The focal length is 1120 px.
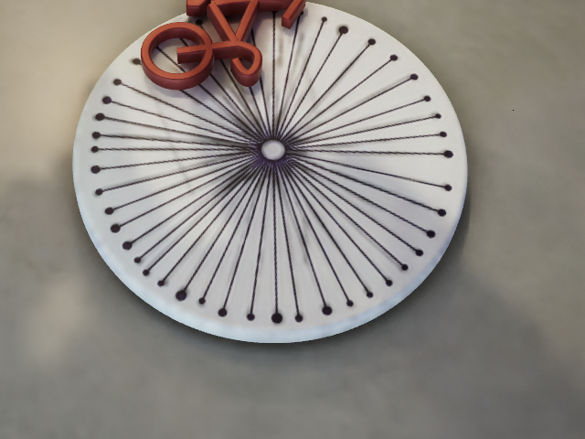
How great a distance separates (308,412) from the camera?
270 mm

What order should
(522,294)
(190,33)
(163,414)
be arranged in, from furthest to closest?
(190,33) → (522,294) → (163,414)

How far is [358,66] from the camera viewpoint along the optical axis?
12.19 inches

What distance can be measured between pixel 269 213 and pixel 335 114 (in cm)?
3.6

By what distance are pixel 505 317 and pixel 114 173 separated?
106mm

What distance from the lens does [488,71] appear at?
0.321 metres

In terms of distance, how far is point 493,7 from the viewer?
0.333 m

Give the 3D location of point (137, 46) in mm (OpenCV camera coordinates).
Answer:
(-43, -48, 309)

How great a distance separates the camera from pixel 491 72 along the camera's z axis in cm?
32.1

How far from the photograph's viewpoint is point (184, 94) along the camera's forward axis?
30.2 centimetres

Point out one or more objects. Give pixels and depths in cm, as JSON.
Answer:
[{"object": "white round coaster", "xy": [214, 233], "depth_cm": 28.2}, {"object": "red bicycle shaped keychain", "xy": [197, 75], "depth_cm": 30.0}]

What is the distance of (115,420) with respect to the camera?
266mm

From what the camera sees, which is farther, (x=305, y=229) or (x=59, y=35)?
(x=59, y=35)

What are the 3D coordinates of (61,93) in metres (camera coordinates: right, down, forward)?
(-0.064, -0.035, 0.310)

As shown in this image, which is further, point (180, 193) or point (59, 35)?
point (59, 35)

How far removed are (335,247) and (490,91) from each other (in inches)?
2.85

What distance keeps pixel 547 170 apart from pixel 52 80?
0.139 m

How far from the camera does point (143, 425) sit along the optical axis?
0.873 ft
